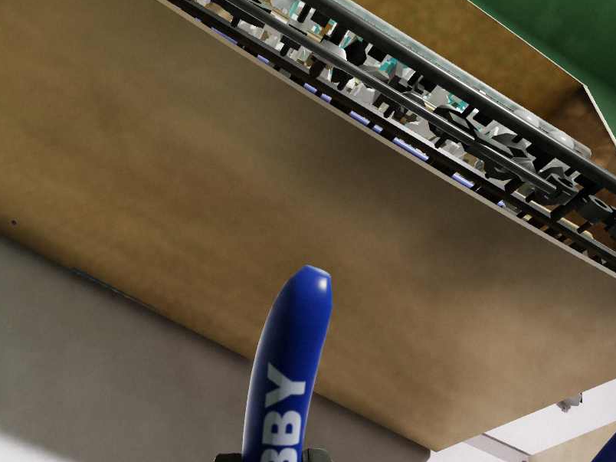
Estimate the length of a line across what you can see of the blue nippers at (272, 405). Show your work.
Actual size ≈ 1.0 cm
Opposite edges: (246, 402), (308, 411)
Size in pixels = √((308 − 246)² + (411 − 402)²) = 63 px
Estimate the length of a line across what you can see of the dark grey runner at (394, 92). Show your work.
Actual size ≈ 2.6 cm
Opposite edges: (375, 125), (419, 54)
Size in pixels = √((419 − 375)² + (125 − 54)²) = 84 px
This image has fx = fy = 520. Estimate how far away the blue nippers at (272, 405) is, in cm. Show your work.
Depth = focal length × actual size / size in pixels = 520 × 1.0 / 63 = 8.3 cm
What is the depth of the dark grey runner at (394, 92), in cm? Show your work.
Depth = focal length × actual size / size in pixels = 520 × 2.6 / 84 = 16.1 cm
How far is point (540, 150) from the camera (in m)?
0.164
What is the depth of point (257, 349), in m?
0.086
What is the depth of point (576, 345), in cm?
21.1
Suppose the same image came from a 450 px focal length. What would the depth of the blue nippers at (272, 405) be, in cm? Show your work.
Depth = focal length × actual size / size in pixels = 450 × 1.0 / 63 = 7.1 cm
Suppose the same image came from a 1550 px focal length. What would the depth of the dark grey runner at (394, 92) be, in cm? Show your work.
Depth = focal length × actual size / size in pixels = 1550 × 2.6 / 84 = 48.0 cm
